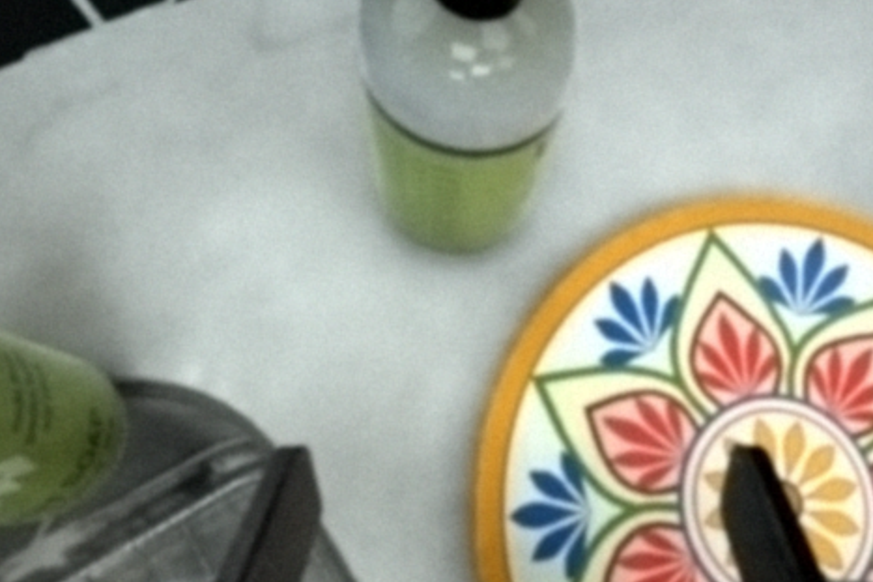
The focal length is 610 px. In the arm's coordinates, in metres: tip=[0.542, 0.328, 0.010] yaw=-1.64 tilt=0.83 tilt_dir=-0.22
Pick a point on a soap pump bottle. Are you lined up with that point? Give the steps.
Soap pump bottle: pixel (429, 75)
Going straight down, the gripper lands at: (483, 460)
Gap right in the image ≈ -0.025 m
Gap up in the image ≈ 0.098 m
Image right, in the arm's axes = (cos(yaw), sin(yaw)) = (cos(-1.64), sin(-1.64)) = (-0.069, -0.998)
Image up, in the arm's axes = (-sin(yaw), cos(yaw)) = (0.998, -0.069)
Move = gap right × image right + gap up × image up = -0.025 × (-0.069, -0.998) + 0.098 × (0.998, -0.069) = (0.100, 0.018) m
Goal = tip + move = (0.542, 0.328) + (0.100, 0.018) = (0.642, 0.346) m
Distance to move = √(0.100² + 0.018²) = 0.102 m
Lined up (within 0.02 m)? 0.102 ≥ 0.02, so no
